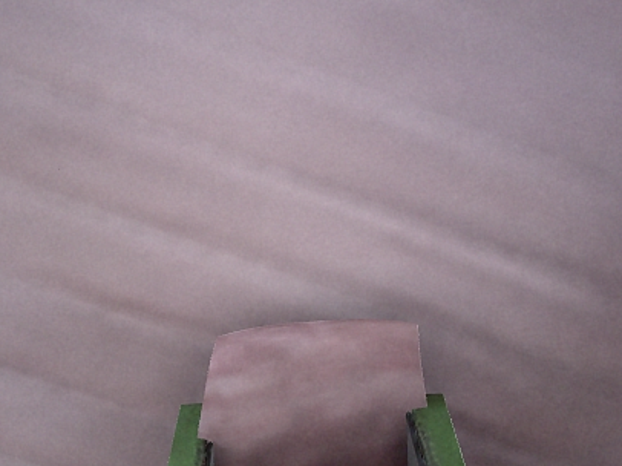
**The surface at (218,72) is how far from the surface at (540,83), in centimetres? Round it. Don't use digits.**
Seven centimetres.

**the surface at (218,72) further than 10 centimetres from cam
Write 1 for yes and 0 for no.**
1

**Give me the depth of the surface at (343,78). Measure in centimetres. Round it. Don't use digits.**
Sixteen centimetres.

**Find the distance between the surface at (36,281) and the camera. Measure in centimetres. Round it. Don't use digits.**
Sixteen centimetres.

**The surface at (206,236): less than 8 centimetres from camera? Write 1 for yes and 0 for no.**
0

